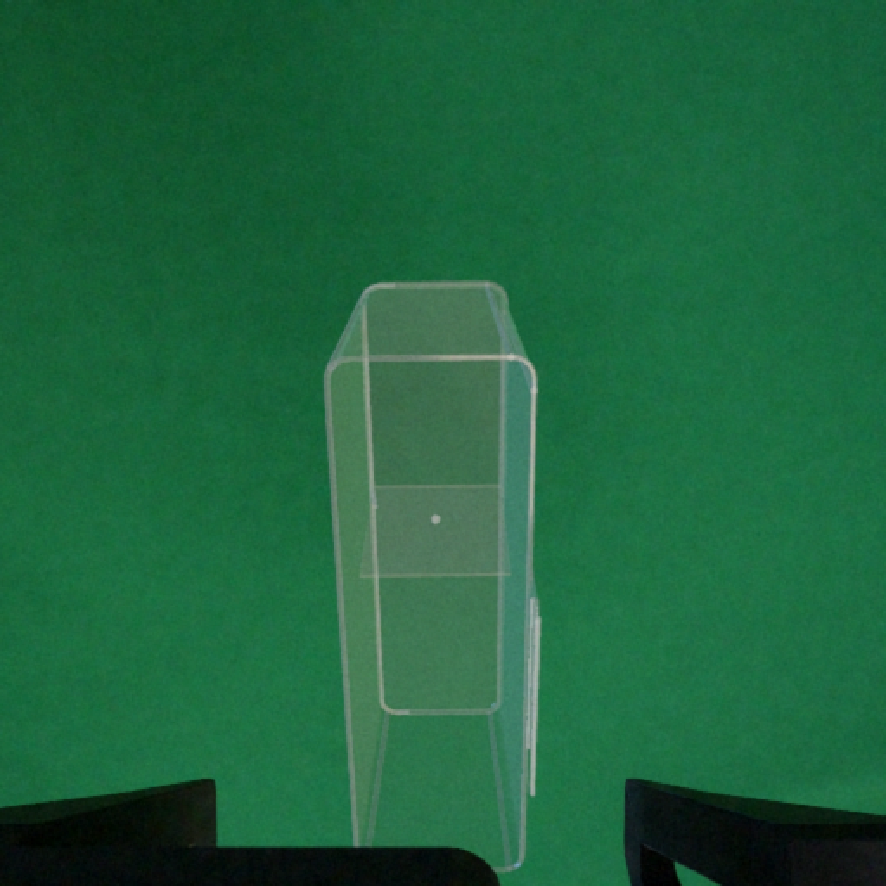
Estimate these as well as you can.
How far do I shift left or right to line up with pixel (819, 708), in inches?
Right by 5.1 in
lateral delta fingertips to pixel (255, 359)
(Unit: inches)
Left by 1.9 in
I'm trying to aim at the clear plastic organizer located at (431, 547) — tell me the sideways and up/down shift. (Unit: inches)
Right by 0.0 in, up by 1.3 in
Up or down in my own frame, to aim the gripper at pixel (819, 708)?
Down
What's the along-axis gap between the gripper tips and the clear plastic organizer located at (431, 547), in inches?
3.0 in
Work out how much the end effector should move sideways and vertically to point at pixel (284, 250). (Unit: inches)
Left by 1.5 in, up by 4.4 in
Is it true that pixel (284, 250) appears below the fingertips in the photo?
No
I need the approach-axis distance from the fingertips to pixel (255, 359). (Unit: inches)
4.1 in
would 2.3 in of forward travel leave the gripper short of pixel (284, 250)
Yes
